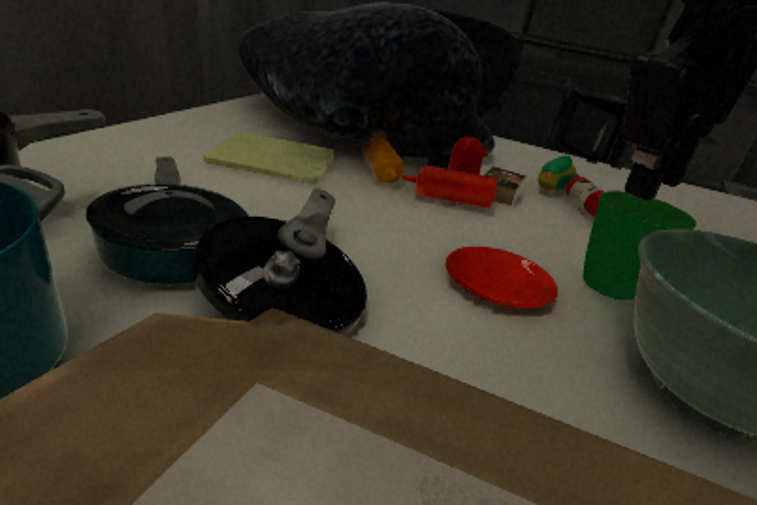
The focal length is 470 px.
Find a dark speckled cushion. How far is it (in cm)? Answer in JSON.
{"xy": [336, 70], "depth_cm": 55.5}
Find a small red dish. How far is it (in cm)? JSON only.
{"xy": [503, 279], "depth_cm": 41.6}
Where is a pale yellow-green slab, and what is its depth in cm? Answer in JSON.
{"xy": [253, 159], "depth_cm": 55.6}
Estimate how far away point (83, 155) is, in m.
0.509
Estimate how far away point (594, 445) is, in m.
0.122
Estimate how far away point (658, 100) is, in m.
0.278
